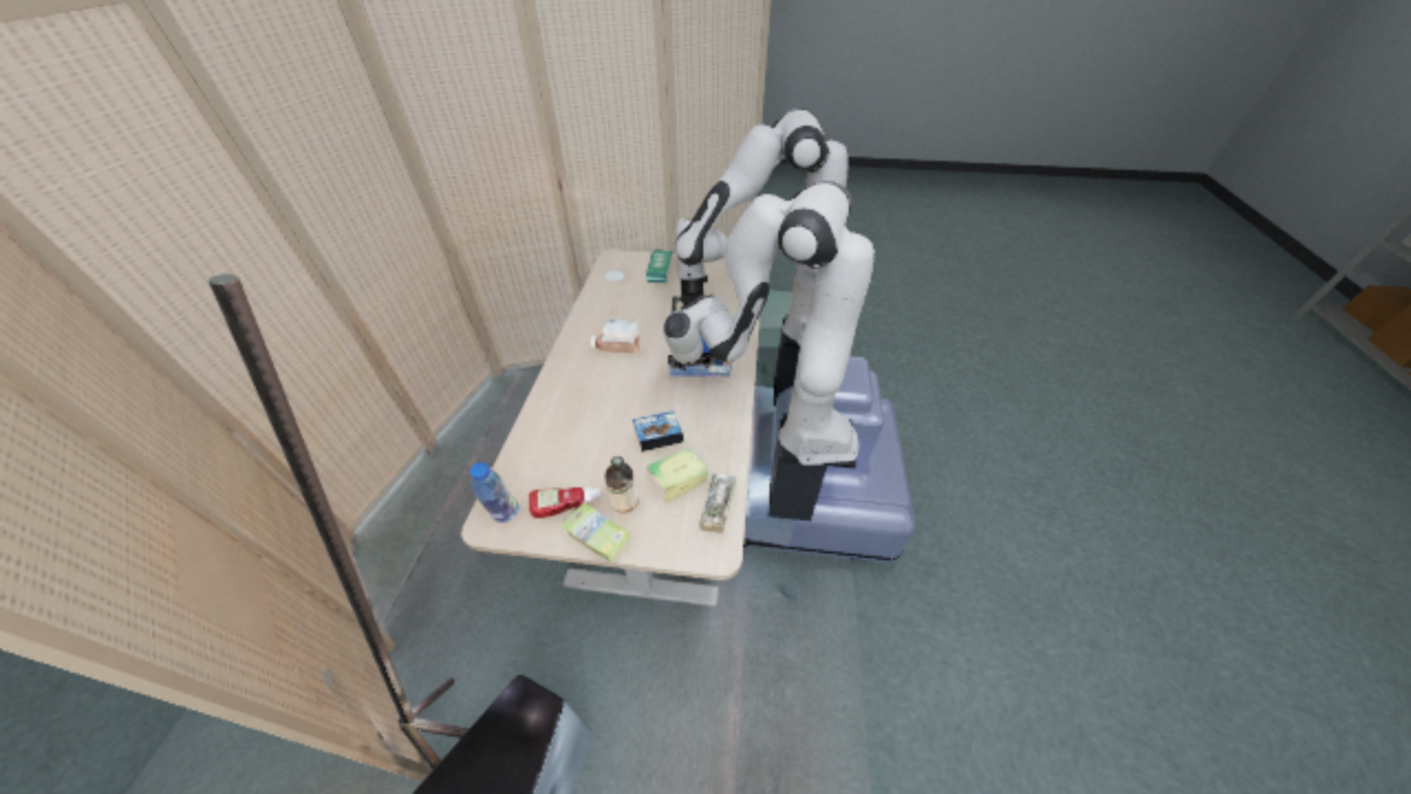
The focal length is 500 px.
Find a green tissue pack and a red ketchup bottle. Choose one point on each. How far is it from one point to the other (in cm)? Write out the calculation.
Green tissue pack: pixel (691, 475), depth ≈ 127.7 cm
Red ketchup bottle: pixel (554, 503), depth ≈ 125.4 cm
Offset across the image ≈ 35.0 cm
Depth offset = 127.7 - 125.4 = 2.3 cm
Distance = √(offset across the image² + depth offset²) = √(35.0² + 2.3²) = 35.1 cm
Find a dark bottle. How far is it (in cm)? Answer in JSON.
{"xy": [622, 484], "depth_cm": 118.3}
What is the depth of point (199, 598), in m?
0.928
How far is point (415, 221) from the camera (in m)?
1.947
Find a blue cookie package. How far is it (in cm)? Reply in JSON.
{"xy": [655, 437], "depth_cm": 138.4}
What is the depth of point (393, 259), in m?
1.900
